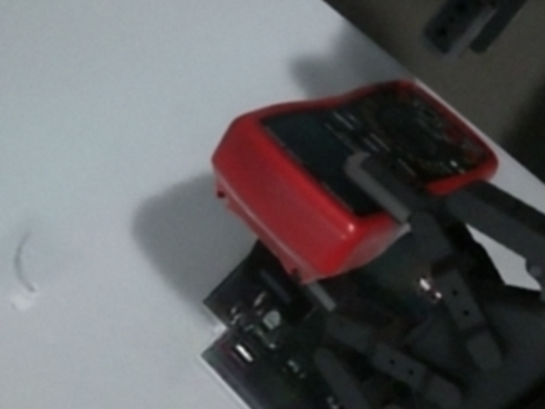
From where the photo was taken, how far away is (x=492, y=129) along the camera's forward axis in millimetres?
1280

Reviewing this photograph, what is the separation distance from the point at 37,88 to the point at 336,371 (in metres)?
0.289

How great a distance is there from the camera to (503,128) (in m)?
1.279

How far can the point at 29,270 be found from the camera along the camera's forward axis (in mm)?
559

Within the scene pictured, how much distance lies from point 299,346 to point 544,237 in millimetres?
204

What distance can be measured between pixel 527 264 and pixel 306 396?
0.190 meters

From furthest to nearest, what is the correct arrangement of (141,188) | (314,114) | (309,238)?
(141,188) → (314,114) → (309,238)

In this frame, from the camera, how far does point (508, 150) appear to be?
1.270 metres

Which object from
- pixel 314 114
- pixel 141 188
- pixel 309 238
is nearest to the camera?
pixel 309 238

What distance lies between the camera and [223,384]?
0.532 metres

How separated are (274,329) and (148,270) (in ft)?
0.273

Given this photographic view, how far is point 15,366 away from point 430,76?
89.6 centimetres

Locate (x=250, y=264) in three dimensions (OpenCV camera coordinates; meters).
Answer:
(-0.012, 0.033, 0.518)

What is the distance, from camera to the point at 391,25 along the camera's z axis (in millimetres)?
1336

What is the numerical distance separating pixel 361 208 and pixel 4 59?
0.315 meters

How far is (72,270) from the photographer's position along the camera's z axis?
1.829ft

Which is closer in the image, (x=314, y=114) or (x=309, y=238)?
(x=309, y=238)

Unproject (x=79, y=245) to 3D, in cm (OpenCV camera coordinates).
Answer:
(-11.8, 2.5, 56.2)

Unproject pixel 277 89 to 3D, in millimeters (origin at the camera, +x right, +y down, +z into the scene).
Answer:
(3, -73, 584)

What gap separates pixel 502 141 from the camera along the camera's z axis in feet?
4.180

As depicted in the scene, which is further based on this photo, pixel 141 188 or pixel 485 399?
pixel 141 188

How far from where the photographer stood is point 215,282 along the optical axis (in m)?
0.550
